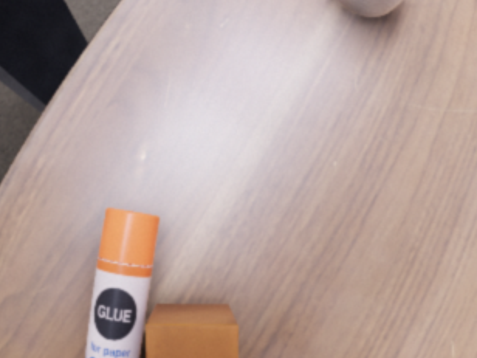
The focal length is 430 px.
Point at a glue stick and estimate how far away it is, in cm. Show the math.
Pixel: (121, 352)
Endpoints: (88, 334), (142, 342)
Apparent span = sqrt((142 - 88)^2 + (342 - 334)^2) = 55 px
Real span ≈ 2.7 cm
Depth = focal length * real span / apparent span = 430 * 2.7 / 55 = 21.1 cm
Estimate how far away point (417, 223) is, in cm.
23.4
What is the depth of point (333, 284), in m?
0.230
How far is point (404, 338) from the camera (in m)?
0.229
